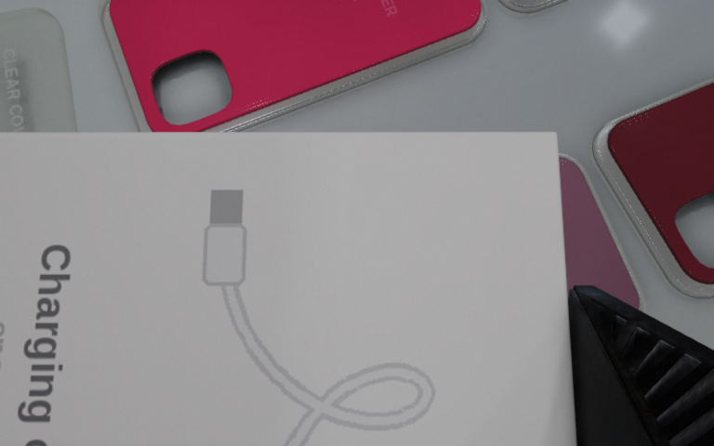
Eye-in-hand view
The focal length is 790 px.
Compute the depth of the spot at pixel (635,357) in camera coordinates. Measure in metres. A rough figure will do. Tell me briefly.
Somewhere near 0.09 m.
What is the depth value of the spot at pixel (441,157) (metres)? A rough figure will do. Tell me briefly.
About 0.10 m.
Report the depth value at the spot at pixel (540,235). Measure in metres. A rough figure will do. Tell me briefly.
Looks like 0.10 m.
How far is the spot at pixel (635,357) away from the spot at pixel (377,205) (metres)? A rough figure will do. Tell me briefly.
Roughly 0.04 m in a straight line.
